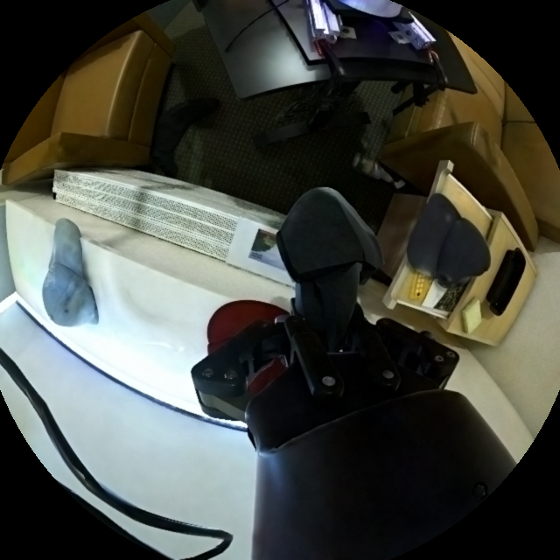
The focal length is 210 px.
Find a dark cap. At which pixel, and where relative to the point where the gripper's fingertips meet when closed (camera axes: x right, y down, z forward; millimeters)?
(446,237), offset (354, -121, 191)

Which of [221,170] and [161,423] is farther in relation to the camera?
[221,170]

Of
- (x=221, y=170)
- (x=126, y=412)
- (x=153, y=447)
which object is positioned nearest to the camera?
(x=153, y=447)

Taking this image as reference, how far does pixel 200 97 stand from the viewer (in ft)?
2.469

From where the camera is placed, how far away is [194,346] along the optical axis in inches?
15.70

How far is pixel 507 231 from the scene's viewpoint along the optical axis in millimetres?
334

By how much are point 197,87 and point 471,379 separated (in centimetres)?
181.0

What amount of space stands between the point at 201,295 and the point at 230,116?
3.266 feet

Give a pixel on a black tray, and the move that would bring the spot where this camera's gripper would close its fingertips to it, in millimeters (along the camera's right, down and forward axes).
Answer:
[510, 275], offset (761, -40, 219)

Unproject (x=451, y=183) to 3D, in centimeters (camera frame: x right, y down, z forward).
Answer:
(40.8, -22.9, 33.3)

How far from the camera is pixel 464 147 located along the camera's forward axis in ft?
1.041

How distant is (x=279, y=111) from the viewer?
0.813 m

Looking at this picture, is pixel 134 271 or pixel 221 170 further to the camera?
pixel 221 170

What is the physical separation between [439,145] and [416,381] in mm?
716

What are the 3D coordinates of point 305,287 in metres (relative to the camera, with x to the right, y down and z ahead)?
(0.016, 0.005, 0.127)

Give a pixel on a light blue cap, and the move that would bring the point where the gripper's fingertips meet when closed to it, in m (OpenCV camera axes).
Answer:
(66, 294), offset (-0.508, 0.009, 0.116)

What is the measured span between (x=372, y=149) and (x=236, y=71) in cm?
94.4

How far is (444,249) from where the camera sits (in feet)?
1.206

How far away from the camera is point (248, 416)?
60 millimetres

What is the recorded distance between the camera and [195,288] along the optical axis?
0.343 meters
